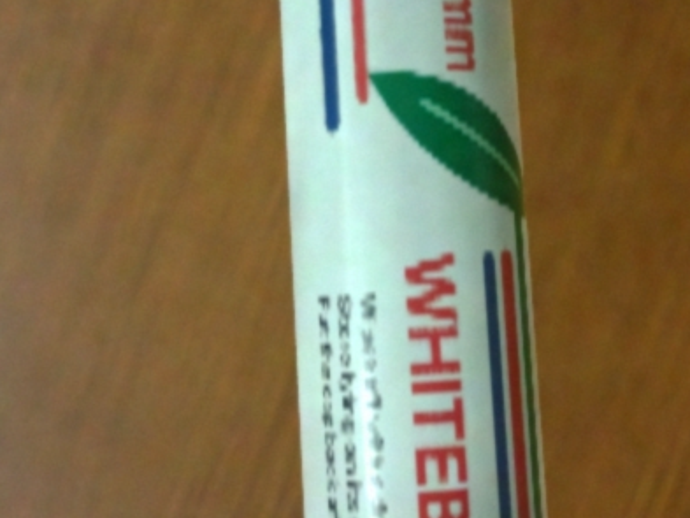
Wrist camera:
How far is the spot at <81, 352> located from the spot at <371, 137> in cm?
About 13 cm

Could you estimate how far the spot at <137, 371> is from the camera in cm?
About 21 cm

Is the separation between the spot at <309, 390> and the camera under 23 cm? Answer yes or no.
Yes

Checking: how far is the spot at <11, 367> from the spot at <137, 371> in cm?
About 2 cm

